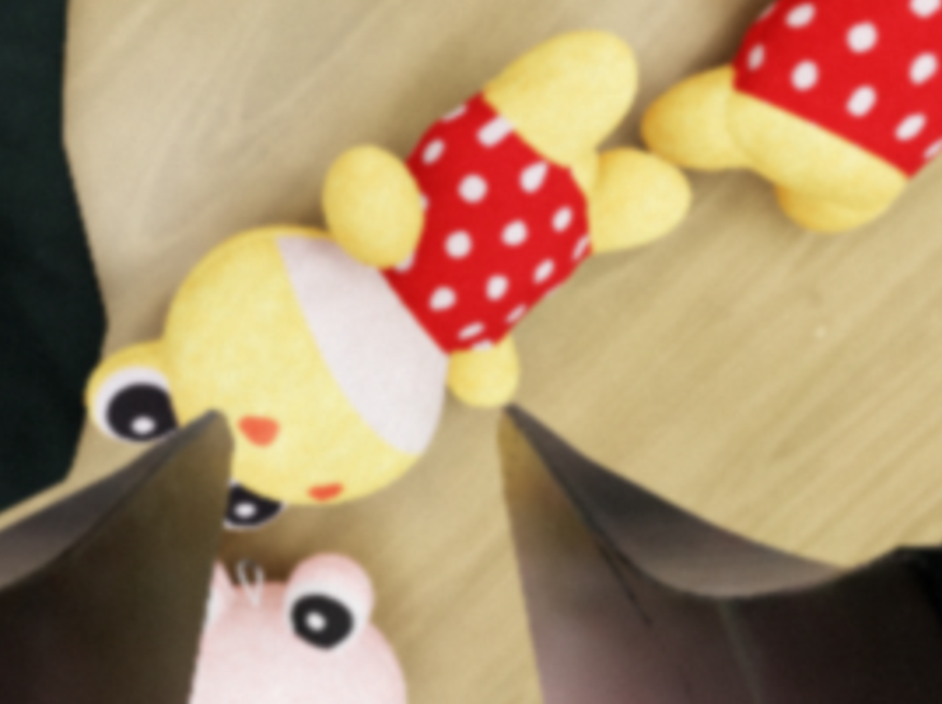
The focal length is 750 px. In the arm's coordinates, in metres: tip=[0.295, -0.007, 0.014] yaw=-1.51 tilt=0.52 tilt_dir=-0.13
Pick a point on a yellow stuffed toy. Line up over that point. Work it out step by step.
Yellow stuffed toy: at (516, 180)
Where the gripper would land: (336, 259)
Offset right in the picture ≈ 0.058 m
Offset up in the picture ≈ 0.022 m
Picture right, in the arm's axes = (cos(yaw), sin(yaw)) = (cos(-1.51), sin(-1.51)) = (0.061, -0.998)
Picture up, in the arm's axes = (-sin(yaw), cos(yaw)) = (0.998, 0.061)
Move = offset right × picture right + offset up × picture up = 0.058 × (0.061, -0.998) + 0.022 × (0.998, 0.061) = (0.025, -0.057) m
Target = tip + move = (0.295, -0.007) + (0.025, -0.057) = (0.320, -0.064) m
Distance to move = √(0.025² + (-0.057)²) = 0.062 m
Lined up before the move (within 0.02 m)? 0.062 ≥ 0.02, so no
